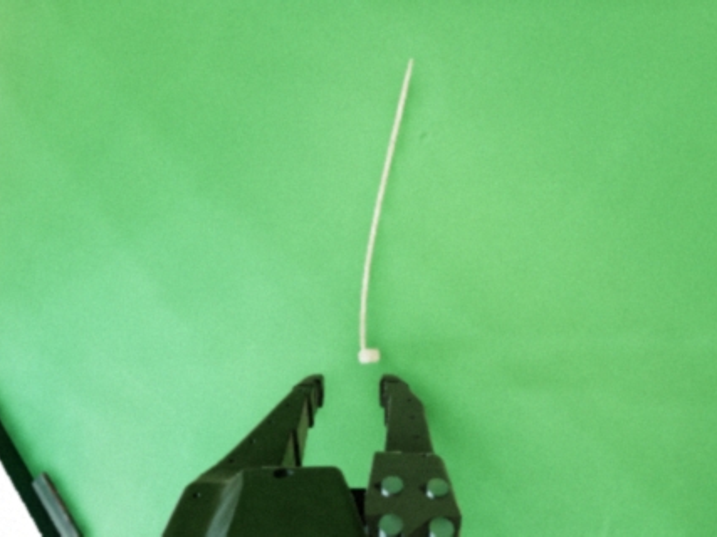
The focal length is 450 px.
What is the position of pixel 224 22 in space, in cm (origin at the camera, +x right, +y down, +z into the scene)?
(-6.2, -11.3, 20.8)

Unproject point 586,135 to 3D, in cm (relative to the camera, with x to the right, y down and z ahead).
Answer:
(8.0, -4.7, 15.5)

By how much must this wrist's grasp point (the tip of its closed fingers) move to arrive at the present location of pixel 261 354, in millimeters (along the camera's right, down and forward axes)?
(-45, -4, 34)

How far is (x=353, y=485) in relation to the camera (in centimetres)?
19.7

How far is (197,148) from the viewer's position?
218 millimetres

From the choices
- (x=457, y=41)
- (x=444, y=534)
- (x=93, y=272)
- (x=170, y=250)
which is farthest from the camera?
(x=93, y=272)

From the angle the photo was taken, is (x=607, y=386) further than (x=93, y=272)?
No

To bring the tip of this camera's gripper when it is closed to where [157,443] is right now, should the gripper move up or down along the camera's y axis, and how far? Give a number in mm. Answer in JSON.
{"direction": "down", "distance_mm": 48}

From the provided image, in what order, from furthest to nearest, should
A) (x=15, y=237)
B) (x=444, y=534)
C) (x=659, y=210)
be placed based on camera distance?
(x=15, y=237)
(x=659, y=210)
(x=444, y=534)

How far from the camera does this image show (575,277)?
0.521ft

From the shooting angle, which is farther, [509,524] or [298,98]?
[298,98]

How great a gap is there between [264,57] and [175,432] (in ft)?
0.621

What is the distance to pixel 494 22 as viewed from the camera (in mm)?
164

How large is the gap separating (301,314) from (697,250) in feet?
0.497

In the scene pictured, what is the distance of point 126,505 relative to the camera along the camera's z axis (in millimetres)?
251

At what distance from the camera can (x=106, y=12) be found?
0.766ft

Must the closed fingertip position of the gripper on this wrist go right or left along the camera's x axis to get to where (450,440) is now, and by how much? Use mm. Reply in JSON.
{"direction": "right", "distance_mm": 38}

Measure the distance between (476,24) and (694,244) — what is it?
0.109 meters

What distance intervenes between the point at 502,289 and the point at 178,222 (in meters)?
0.158

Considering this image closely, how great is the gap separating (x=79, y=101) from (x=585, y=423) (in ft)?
0.942

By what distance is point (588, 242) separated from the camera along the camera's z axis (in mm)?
157

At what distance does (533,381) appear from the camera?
167mm

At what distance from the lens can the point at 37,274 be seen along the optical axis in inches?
10.46

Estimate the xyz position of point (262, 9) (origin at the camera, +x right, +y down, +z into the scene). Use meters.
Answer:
(-0.042, -0.115, 0.200)

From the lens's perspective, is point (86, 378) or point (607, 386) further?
point (86, 378)

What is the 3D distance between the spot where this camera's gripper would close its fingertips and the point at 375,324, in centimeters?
2.5

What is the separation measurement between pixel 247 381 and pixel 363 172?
11.3 centimetres
